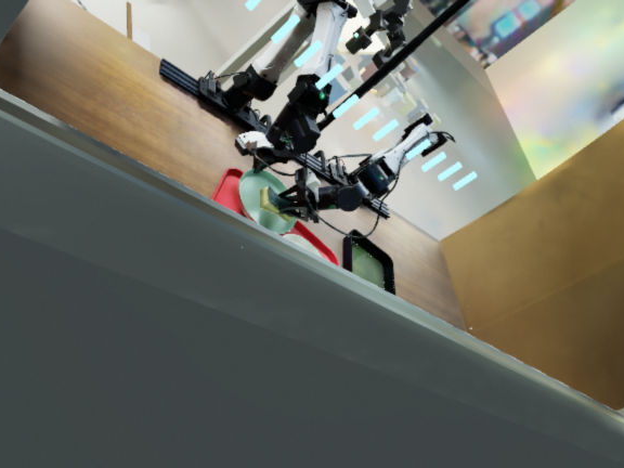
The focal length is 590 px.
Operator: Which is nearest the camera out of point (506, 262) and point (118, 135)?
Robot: point (118, 135)
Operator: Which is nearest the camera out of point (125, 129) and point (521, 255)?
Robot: point (125, 129)
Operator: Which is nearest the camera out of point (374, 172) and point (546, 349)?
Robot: point (374, 172)
